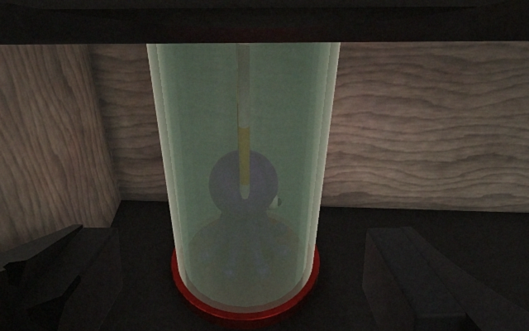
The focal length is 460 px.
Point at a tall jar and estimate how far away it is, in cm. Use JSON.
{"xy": [235, 200], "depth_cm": 12.8}
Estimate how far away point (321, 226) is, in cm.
20.2
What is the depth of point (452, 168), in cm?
19.8
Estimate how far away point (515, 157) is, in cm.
19.3
